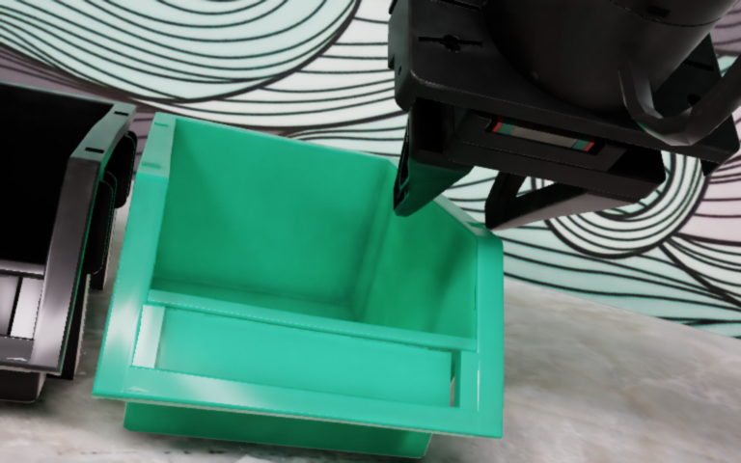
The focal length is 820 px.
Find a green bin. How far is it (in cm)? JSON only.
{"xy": [360, 293], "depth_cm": 39.6}
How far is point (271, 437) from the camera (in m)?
0.265
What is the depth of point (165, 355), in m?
0.229
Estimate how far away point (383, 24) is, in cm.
57.5
